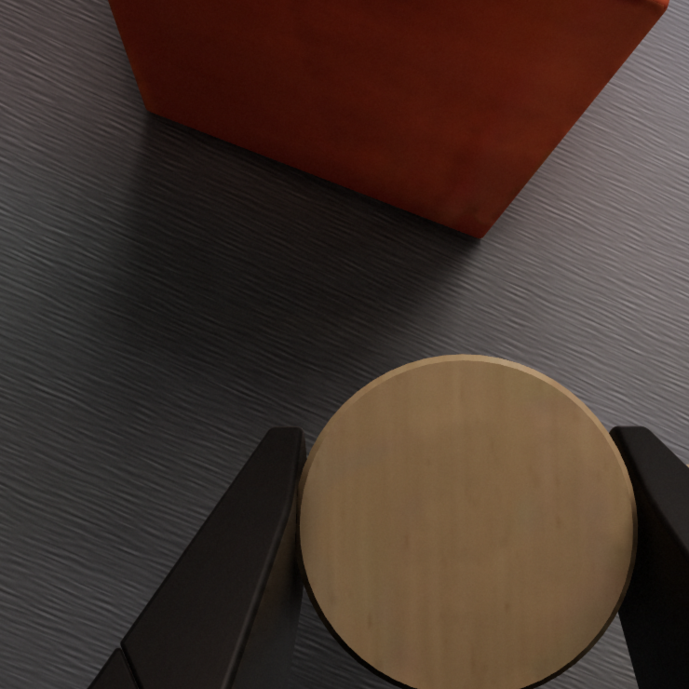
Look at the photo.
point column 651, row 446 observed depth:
3.3 inches
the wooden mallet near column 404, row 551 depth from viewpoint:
3.1 inches
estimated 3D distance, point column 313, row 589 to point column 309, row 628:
4.2 inches
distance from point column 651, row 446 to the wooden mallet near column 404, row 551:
1.2 inches
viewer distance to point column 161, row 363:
7.3 inches
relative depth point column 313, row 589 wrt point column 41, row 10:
-4.8 inches
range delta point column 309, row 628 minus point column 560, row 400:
3.8 inches
